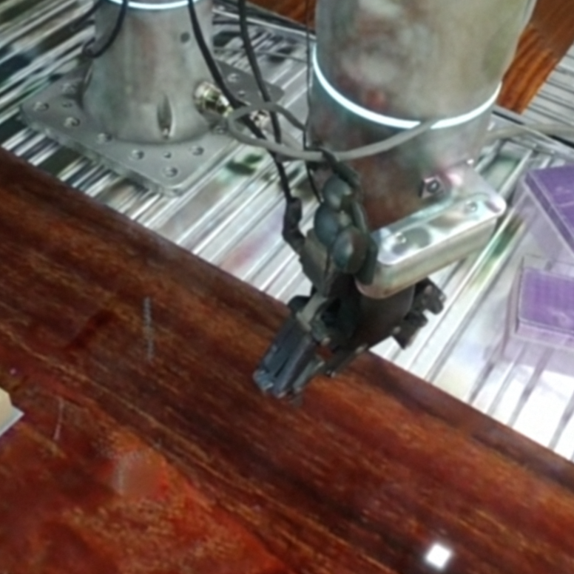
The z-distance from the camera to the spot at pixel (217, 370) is 30.7 inches.
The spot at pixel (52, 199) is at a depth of 35.8 inches.
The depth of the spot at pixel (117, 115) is 37.3 inches.
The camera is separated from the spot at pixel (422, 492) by 28.1 inches.
